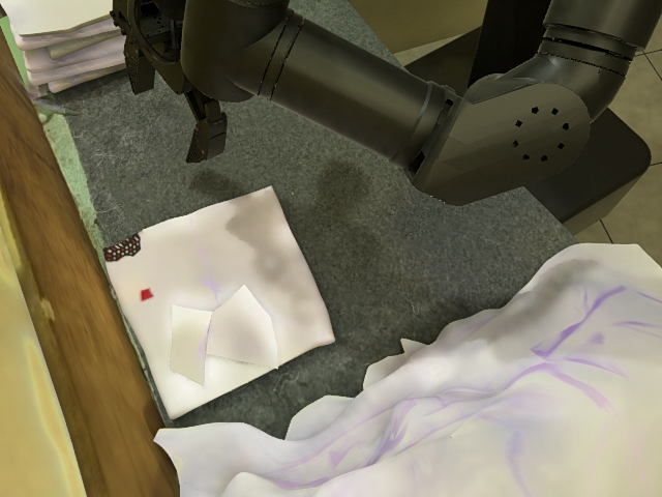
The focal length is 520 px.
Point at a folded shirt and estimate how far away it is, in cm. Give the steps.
Location: (208, 265)
Endpoints: (135, 334), (305, 259)
Span in pixels = sqrt((305 - 135)**2 + (334 - 259)**2) = 186 px
Actual span ~ 23.1 cm
Depth = focal length * actual span / span in pixels = 520 * 23.1 / 186 = 64.6 cm
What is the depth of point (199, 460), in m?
0.543
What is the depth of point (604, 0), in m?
0.396
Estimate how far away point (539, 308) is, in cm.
57.2
